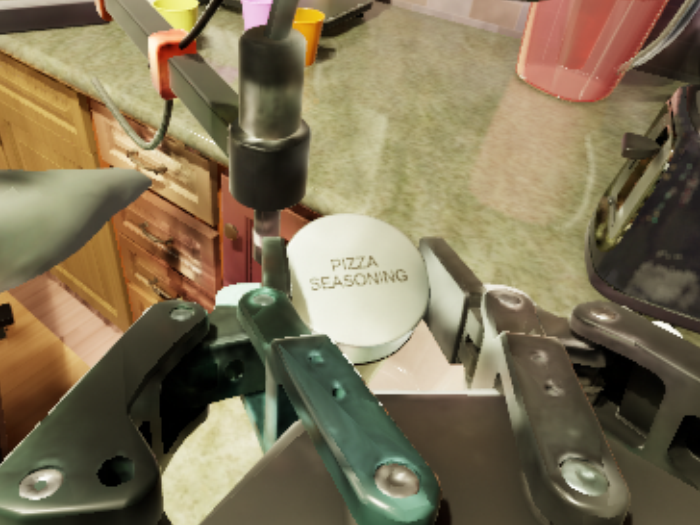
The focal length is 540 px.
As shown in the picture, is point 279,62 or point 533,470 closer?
point 533,470

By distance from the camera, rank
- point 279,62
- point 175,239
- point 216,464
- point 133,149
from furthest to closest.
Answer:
point 175,239
point 133,149
point 216,464
point 279,62

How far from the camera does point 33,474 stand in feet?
0.230

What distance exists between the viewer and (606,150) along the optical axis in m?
0.860

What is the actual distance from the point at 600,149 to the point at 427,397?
857 mm

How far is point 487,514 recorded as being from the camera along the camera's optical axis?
7.9cm

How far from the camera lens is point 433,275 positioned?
159 millimetres

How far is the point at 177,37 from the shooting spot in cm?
29.8

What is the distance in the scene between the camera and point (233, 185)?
0.250 m

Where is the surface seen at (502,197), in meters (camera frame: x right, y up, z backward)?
(0.190, 0.085, -0.741)

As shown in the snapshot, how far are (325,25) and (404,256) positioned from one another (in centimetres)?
102.5

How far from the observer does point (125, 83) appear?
873 mm

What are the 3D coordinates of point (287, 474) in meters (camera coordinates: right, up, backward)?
(-0.010, -0.031, -0.081)

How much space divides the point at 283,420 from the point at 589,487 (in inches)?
1.95

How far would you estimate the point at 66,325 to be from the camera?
1.597 metres

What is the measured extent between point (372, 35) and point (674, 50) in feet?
1.749
